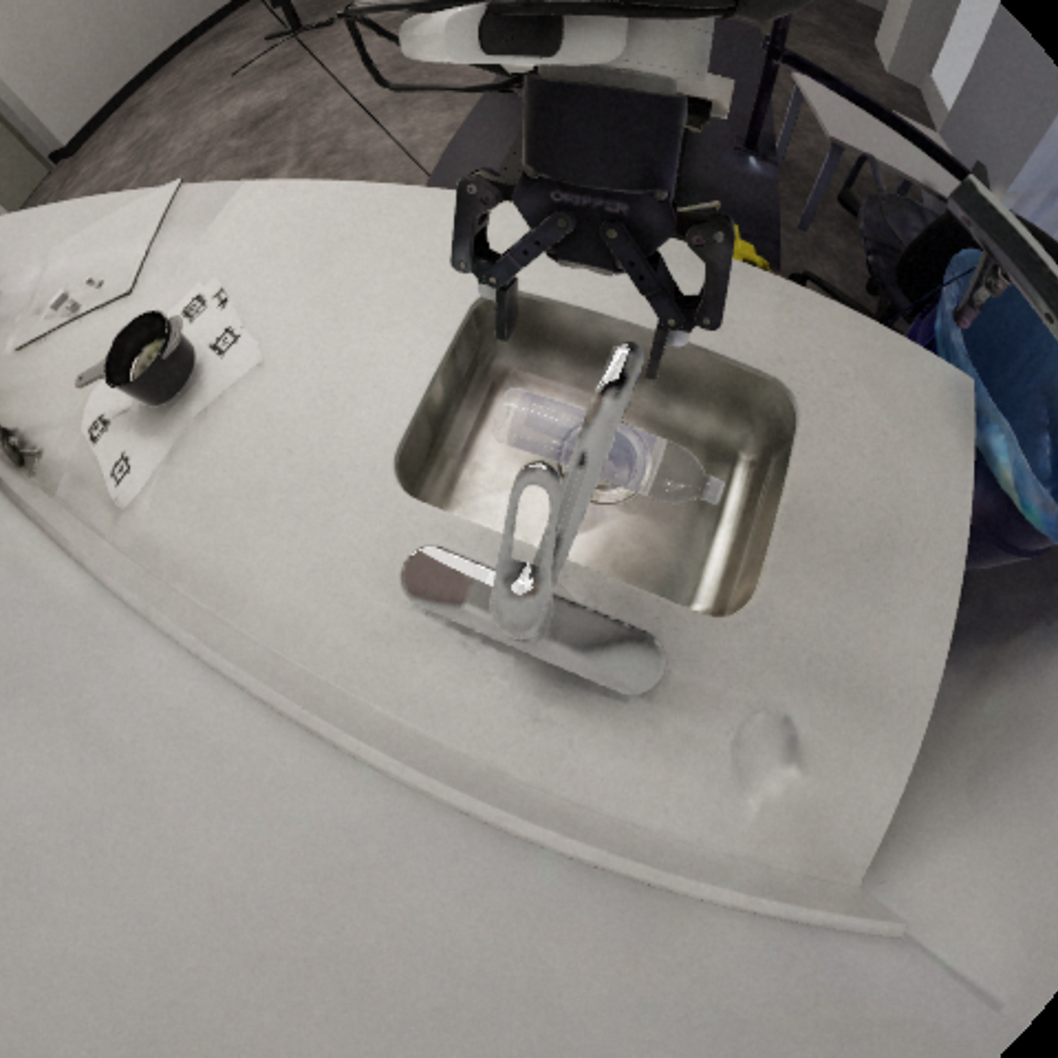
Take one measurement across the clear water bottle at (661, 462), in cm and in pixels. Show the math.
Real size: about 7.1 cm
Edge pixels: (648, 498), (670, 440)
Size in the image = sqrt((670 - 648)^2 + (498 - 440)^2) = 62 px
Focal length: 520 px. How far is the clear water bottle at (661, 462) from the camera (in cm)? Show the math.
Depth = focal length * real size / size in the image = 520 * 7.1 / 62 = 59.5 cm
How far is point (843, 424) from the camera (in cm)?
44.0
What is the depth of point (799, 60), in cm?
46.3
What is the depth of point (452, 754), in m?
0.424
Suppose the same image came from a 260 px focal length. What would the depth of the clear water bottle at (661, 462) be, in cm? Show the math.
Depth = focal length * real size / size in the image = 260 * 7.1 / 62 = 29.8 cm
